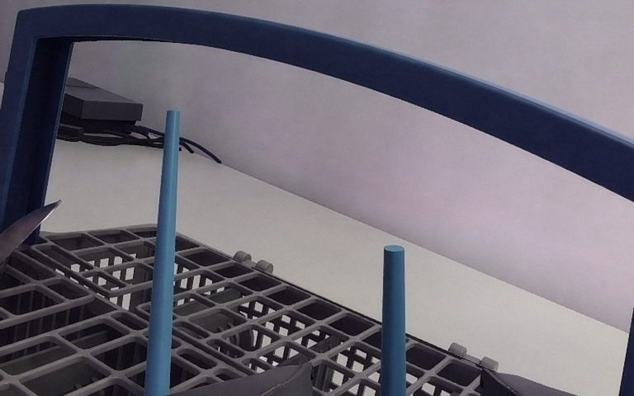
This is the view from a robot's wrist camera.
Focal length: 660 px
The gripper's vertical error to the grey cutlery basket at (31, 115), expressed in its own frame, is 4.4 centimetres up.
To land the fingertips on the utensil at (9, 234), translate the gripper 11.7 centimetres to the left, 0.9 centimetres up and 8.2 centimetres forward.
Lining up the fingers on the surface at (410, 89) means moving them 0.3 centimetres to the right and 5.2 centimetres up.
Straight-line range from the fingertips to the surface at (259, 44): 9.4 centimetres.
In the left-right direction, the grey cutlery basket at (31, 115) is displaced from the claw by 12.8 centimetres to the left.
To be in line with the surface at (265, 275), the fingertips should slide 5.0 centimetres to the left.
The axial distance from the jaws to the grey cutlery basket at (31, 115) is 11.8 centimetres.
